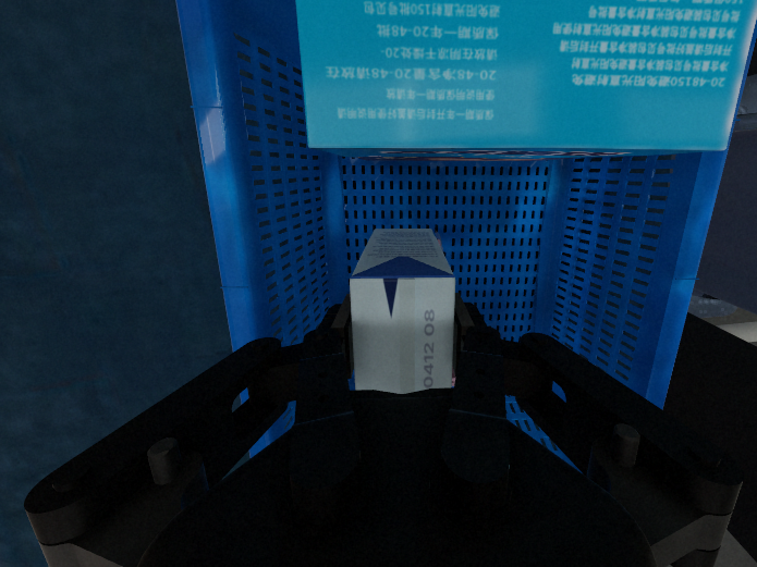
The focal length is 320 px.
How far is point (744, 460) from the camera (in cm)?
32.3
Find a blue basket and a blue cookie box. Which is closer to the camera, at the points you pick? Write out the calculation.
Blue basket: pixel (207, 4), depth ≈ 13.5 cm
Blue cookie box: pixel (627, 56), depth ≈ 9.4 cm
Comparison: 9.4 < 13.5
Answer: blue cookie box
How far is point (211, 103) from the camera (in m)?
0.14
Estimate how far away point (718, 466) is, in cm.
6.2
